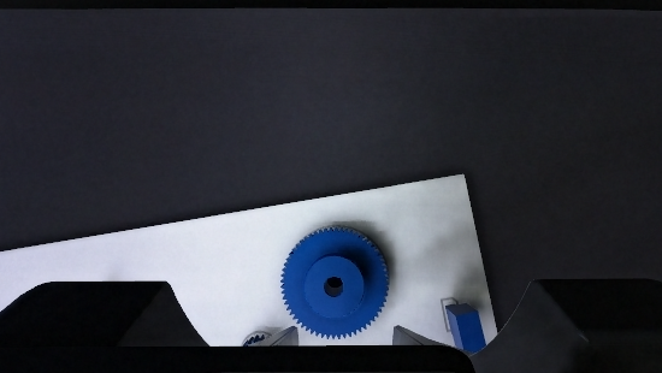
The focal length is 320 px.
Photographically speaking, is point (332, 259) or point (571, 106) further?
point (571, 106)

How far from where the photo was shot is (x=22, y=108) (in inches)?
8.71

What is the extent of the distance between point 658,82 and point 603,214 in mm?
97

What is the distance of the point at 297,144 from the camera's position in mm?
210

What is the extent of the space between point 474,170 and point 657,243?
121mm

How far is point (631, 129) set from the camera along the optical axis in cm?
20.1

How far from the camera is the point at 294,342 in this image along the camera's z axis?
0.447 feet

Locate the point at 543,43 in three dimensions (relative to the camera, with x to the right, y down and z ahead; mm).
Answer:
(142, -95, 209)

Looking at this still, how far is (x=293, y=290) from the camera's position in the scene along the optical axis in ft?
0.61

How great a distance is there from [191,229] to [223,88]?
0.307 feet

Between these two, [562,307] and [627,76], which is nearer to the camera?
[562,307]

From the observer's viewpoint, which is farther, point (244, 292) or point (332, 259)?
point (244, 292)

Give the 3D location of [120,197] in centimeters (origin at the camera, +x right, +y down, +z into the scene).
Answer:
(-13.5, 0.7, 21.2)

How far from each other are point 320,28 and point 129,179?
161 mm

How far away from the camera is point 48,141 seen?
0.22 meters

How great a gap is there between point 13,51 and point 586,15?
38.8cm

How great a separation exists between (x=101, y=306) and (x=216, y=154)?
17.9 cm

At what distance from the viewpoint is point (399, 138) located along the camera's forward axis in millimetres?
207

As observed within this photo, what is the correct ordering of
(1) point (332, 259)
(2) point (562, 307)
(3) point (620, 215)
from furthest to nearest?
(3) point (620, 215)
(1) point (332, 259)
(2) point (562, 307)

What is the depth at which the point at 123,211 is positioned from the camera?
0.21m

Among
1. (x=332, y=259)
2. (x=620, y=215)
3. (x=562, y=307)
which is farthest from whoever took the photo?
(x=620, y=215)

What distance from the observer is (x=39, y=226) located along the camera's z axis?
21.3 centimetres

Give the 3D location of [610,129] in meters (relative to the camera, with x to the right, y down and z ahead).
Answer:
(0.181, -0.037, 0.202)
